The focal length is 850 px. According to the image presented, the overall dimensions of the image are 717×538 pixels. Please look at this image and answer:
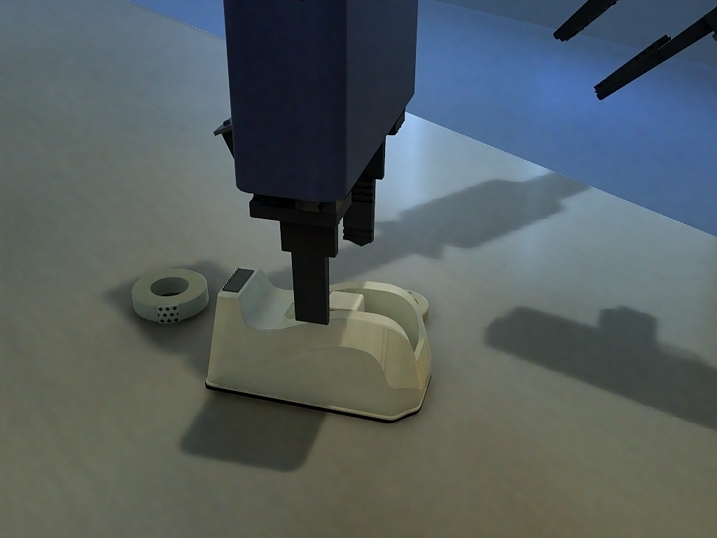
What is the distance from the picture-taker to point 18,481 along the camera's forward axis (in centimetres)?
40.2

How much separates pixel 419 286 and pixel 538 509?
0.204m

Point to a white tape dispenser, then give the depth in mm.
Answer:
(261, 348), 442 mm

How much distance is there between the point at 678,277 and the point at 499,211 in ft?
0.479

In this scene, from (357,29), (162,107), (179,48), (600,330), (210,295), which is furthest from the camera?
(179,48)

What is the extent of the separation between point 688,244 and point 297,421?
33.2 centimetres

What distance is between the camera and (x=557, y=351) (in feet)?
1.620

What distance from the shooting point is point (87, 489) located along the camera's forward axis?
397 millimetres

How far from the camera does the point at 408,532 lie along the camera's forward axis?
1.225 ft

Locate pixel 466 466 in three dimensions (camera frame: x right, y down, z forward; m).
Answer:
(0.052, 0.095, 0.410)

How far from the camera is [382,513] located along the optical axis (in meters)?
0.383

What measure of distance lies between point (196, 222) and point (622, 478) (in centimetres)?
37.1

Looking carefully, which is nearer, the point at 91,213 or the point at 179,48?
the point at 91,213

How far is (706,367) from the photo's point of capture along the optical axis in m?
0.480

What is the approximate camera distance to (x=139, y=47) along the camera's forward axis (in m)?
1.085

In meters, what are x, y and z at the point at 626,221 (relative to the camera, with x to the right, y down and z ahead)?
(0.203, -0.036, 0.643)

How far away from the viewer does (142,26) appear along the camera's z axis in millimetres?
1182

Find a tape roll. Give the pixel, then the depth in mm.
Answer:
(190,301), 520 mm

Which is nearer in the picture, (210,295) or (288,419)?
(288,419)
